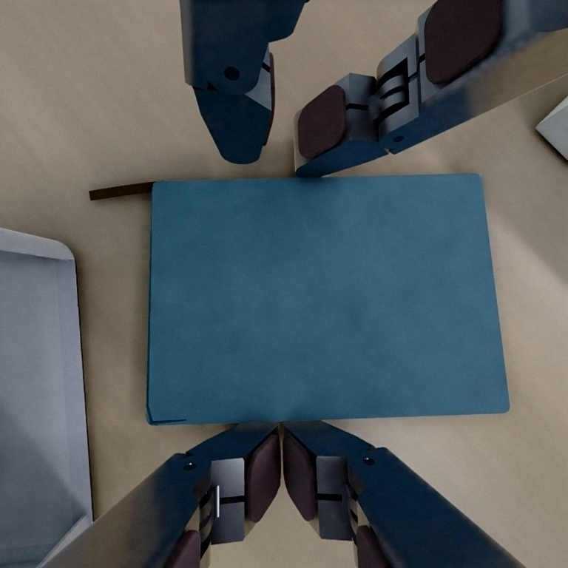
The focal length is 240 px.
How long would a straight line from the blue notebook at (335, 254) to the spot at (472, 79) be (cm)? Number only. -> 9.2
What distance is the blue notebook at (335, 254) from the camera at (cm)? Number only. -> 15.2
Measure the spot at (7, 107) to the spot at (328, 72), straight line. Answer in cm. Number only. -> 22.7
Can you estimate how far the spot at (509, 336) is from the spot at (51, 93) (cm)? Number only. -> 35.9
